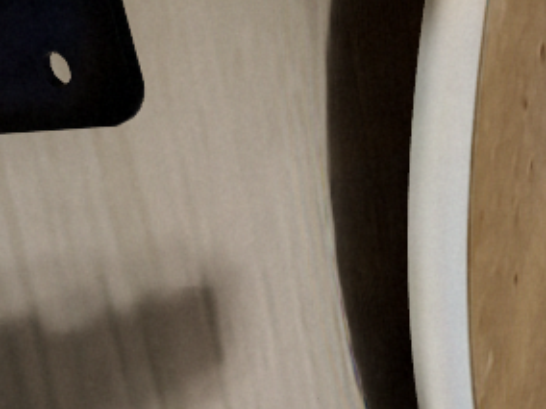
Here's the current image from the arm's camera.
Give me the range from the camera to the spot at (x=289, y=95). Use cm. Answer: 25.9
I'd like to know which is nearer the camera: the spot at (x=56, y=319) or the spot at (x=443, y=183). Answer: spot at (x=56, y=319)
I want to know how far the spot at (x=435, y=354) is from the camera. Use cm. Answer: 25.5
